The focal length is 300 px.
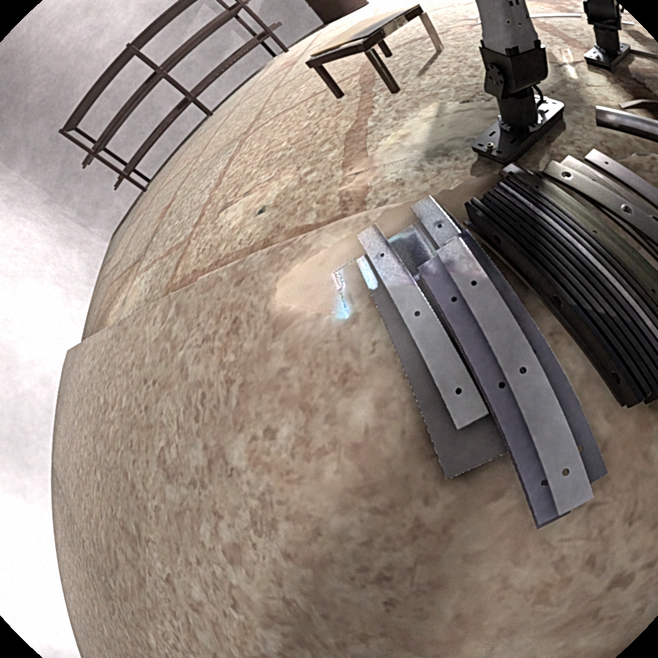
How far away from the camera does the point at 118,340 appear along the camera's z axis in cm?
65.8

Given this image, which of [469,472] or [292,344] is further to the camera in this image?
[292,344]

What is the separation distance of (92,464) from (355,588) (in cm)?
72.0

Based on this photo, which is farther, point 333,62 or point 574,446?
point 333,62

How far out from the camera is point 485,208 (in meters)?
0.193

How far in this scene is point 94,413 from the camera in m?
0.615

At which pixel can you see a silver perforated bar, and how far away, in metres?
(432, 329), 0.192 metres

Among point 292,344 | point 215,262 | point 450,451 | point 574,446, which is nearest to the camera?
point 574,446

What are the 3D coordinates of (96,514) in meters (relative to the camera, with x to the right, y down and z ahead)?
(-0.529, 0.422, 0.446)

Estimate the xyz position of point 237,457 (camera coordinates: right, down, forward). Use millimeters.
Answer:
(-92, 130, 275)

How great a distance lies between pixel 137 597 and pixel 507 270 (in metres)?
0.672

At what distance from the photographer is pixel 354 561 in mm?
175

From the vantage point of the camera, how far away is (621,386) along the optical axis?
0.111m

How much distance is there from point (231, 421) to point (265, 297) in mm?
145

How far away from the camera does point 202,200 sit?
0.986m

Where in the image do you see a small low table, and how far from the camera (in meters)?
[380, 24], 0.470 meters

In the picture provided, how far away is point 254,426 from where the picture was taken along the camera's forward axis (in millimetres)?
279

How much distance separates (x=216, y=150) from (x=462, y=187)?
1.457 m

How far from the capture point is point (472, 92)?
1.428ft
